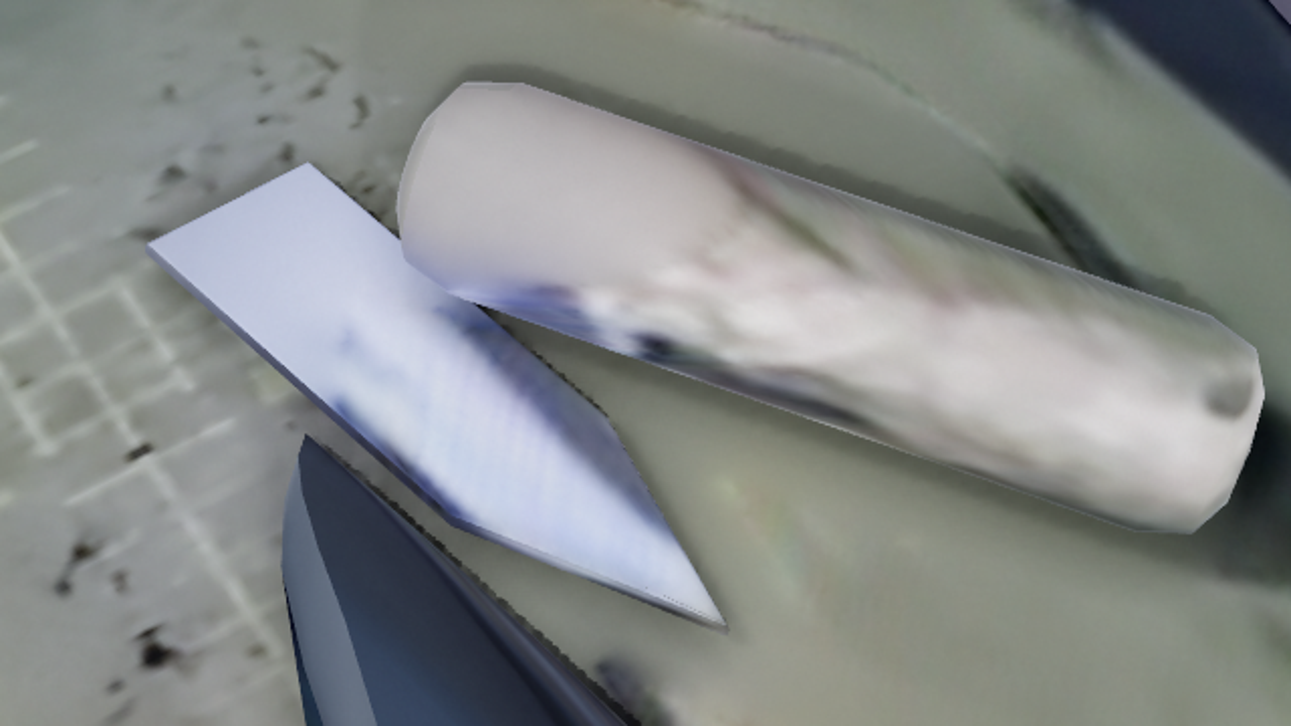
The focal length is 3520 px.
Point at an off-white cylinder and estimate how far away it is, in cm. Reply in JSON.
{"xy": [519, 238], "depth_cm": 53.3}
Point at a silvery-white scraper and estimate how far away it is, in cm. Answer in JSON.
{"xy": [309, 259], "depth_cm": 55.7}
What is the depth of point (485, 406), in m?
0.545
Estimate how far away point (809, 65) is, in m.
0.591
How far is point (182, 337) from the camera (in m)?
0.554
